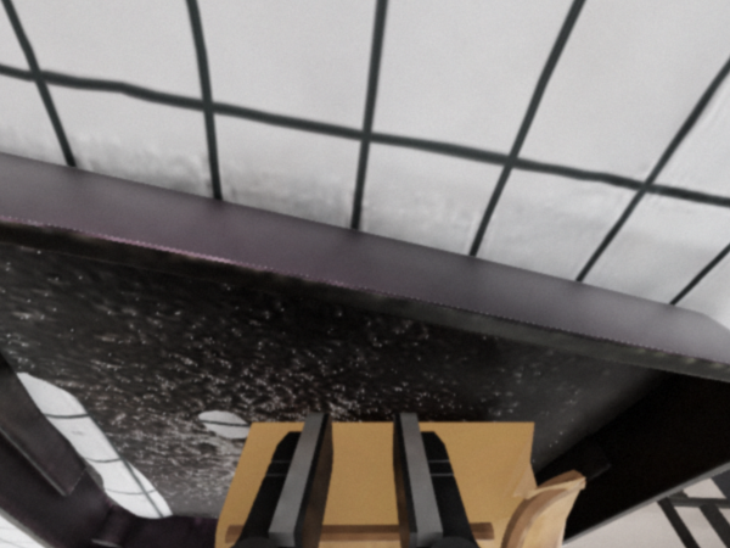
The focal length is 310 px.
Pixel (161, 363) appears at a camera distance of 12.7 cm.
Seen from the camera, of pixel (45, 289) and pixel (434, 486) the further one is pixel (45, 289).
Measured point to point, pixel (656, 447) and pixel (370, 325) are 13.1 cm apart.
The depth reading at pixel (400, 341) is 11.5 cm.
